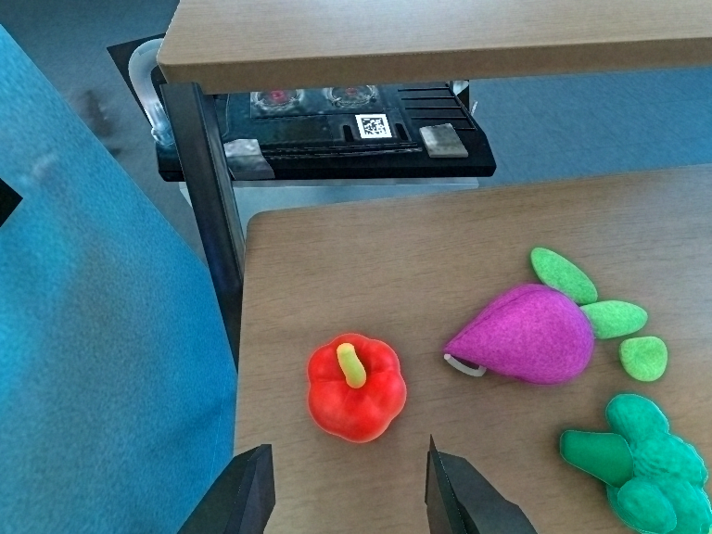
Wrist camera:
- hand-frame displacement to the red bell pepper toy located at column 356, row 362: right: 3 millimetres / up: 30 millimetres / forward: 21 millimetres
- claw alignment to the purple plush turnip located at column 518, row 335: right: 86 millimetres / up: 23 millimetres
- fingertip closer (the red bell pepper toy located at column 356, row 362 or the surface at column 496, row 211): the red bell pepper toy located at column 356, row 362
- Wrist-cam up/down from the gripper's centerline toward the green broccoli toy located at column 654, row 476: down
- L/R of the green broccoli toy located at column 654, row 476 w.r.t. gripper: right
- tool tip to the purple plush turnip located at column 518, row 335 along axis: 59 millimetres
